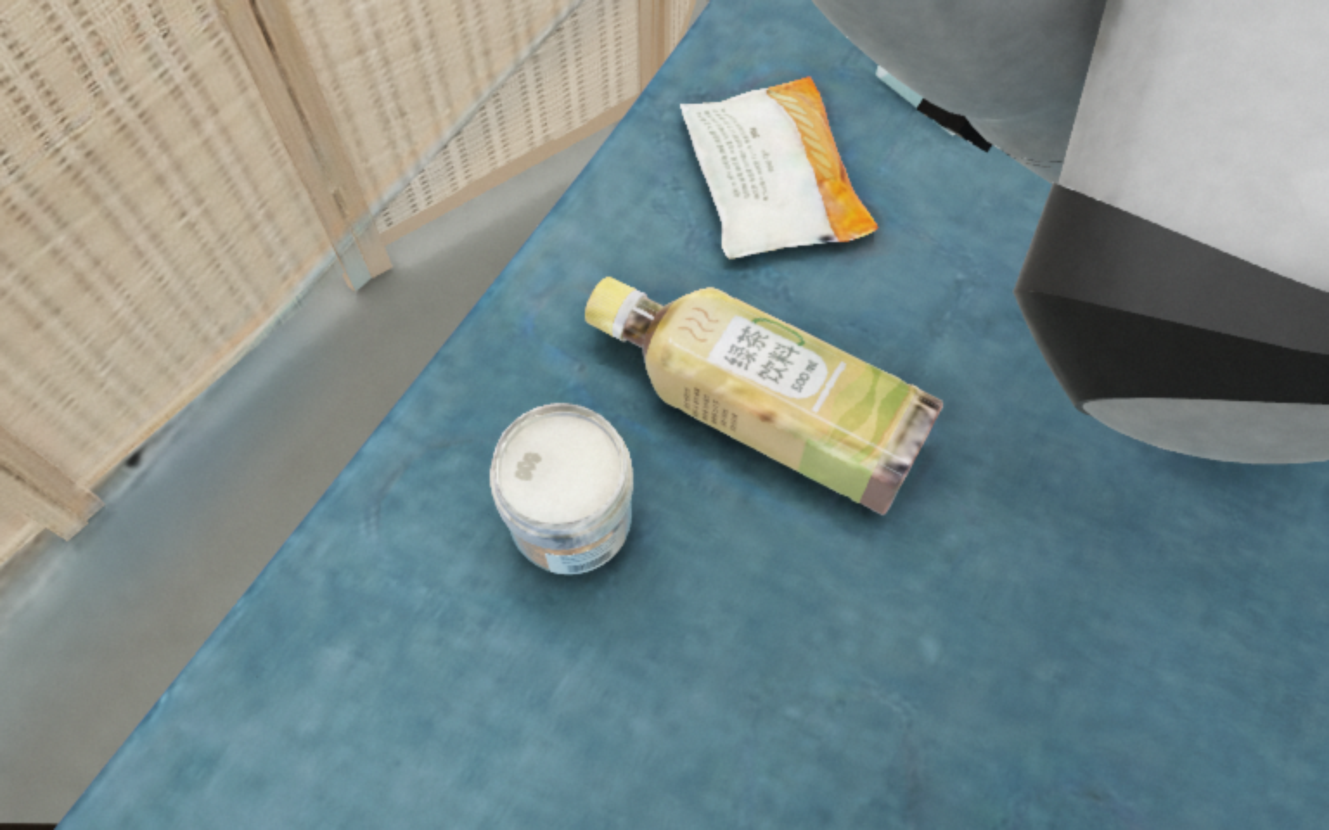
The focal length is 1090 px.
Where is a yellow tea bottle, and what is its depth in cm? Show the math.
Location: (855, 417)
Edges: (618, 310), (915, 459)
Apparent size = sqrt((915 - 618)^2 + (459 - 310)^2) = 332 px
Physical size ≈ 18.5 cm
Depth = focal length * physical size / apparent size = 1090 * 18.5 / 332 = 60.7 cm
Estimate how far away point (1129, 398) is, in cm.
24.9
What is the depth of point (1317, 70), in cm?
21.9
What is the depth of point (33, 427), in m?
1.228
